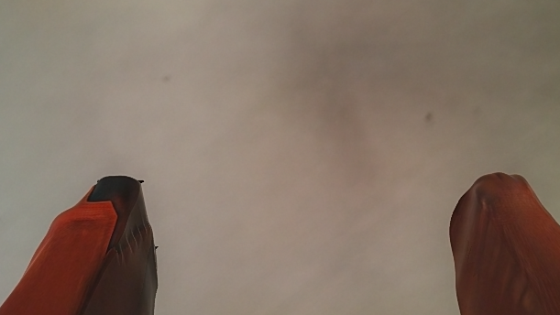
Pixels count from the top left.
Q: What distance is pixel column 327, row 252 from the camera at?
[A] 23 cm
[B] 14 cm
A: B
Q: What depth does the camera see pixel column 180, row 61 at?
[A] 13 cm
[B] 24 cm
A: A
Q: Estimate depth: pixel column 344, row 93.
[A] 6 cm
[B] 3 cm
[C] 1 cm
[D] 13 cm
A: D
